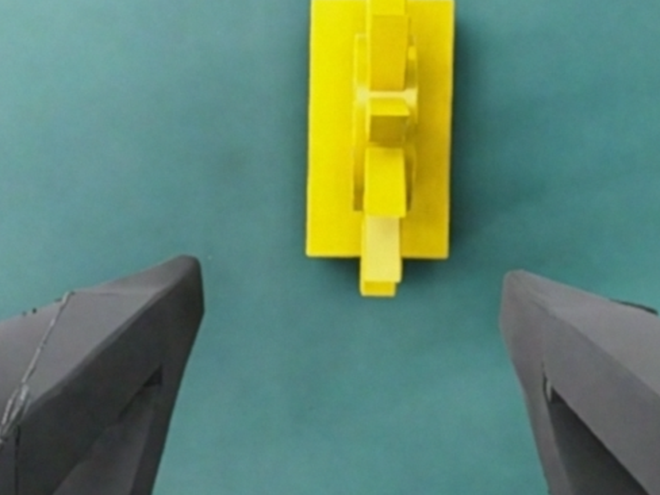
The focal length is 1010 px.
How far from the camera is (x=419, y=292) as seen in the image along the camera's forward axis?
204 millimetres

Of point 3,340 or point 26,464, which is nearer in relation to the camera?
point 26,464

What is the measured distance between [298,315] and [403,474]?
0.039 metres

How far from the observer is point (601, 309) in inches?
5.28

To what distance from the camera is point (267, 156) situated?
7.98 inches

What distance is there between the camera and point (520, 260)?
8.01 inches

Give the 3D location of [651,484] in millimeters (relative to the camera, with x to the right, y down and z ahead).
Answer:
(31, 23, 100)

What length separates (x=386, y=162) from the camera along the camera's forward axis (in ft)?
0.521

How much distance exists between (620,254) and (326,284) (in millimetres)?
59

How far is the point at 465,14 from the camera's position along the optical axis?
20.0cm

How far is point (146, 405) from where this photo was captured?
13.8 centimetres

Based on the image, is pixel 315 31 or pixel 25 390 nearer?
pixel 25 390

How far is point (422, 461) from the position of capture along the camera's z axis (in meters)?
0.207

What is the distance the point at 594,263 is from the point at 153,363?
4.08 inches

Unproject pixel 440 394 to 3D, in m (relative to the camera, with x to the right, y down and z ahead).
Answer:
(0.022, 0.030, 0.205)

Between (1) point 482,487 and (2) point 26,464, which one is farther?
(1) point 482,487

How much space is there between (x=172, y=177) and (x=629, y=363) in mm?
117
